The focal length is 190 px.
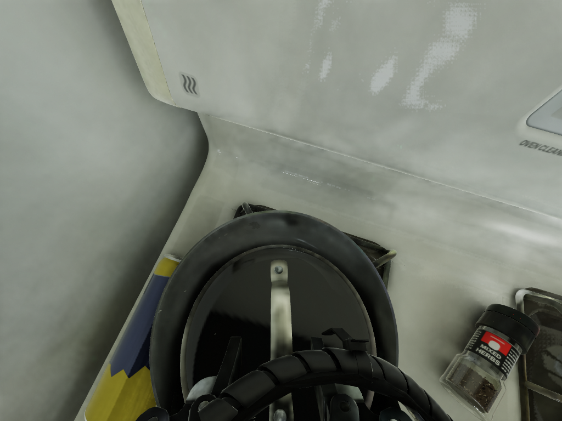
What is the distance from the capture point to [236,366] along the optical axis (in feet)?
0.368

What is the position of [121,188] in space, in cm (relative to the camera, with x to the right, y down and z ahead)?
(-16.5, -2.2, 20.1)

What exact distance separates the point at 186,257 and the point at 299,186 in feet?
0.576

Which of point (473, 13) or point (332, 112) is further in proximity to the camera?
point (332, 112)

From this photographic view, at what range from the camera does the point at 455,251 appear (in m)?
0.275

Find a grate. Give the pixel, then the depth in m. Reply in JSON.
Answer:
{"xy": [525, 399], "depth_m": 0.224}

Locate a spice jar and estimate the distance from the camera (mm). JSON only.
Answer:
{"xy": [516, 330], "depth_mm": 210}

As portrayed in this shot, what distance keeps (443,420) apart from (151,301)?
223 millimetres

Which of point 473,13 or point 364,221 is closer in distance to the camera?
point 473,13

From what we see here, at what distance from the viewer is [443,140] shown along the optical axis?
0.130m

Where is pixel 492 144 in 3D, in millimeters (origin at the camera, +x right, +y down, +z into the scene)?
(135, -42, 125)

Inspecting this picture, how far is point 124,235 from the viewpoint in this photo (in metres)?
0.224

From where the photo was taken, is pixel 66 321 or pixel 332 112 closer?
pixel 332 112

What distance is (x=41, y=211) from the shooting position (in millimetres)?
143

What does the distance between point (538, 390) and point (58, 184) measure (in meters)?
0.511

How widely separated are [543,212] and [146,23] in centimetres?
31.9

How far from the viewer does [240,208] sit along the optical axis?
274mm

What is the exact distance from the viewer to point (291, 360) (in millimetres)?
75

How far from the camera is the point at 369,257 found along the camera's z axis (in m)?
0.273
